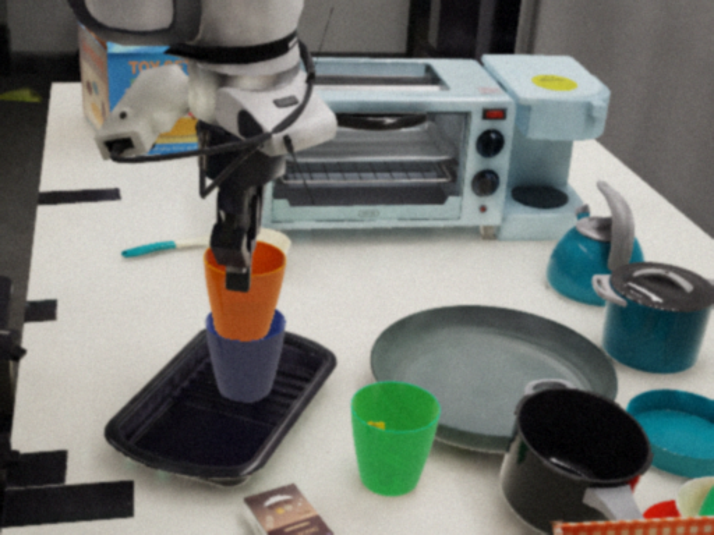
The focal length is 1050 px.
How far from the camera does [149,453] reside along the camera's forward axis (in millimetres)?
911

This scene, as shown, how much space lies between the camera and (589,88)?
136.1cm

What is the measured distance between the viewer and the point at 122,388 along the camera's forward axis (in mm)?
1052

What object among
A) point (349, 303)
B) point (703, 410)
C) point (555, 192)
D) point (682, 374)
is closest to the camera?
point (703, 410)

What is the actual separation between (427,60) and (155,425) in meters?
0.698

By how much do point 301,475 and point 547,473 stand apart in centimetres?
22.7

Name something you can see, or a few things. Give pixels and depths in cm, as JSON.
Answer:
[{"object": "black pot", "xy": [578, 432], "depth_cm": 94.3}, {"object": "cookware", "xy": [654, 279], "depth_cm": 113.3}, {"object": "green cup", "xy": [382, 454], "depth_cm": 89.0}, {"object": "teal pot", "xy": [654, 342], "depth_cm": 110.9}, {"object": "black grill tray", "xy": [228, 439], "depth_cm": 98.0}]

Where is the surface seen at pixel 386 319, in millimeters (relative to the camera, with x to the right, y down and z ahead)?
(34, 60, 1206)

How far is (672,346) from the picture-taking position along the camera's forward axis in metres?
1.110

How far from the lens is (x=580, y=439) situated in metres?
0.945

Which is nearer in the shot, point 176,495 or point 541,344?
point 176,495

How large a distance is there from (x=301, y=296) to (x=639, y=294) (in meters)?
0.387

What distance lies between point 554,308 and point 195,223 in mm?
490

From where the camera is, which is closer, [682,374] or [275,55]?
[275,55]

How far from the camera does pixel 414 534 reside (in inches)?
34.72

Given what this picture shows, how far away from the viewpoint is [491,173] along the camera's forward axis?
135.4 cm

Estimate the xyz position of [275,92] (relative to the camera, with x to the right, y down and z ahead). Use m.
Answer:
(-0.063, -0.134, 0.809)

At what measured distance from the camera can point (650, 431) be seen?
103.0 cm
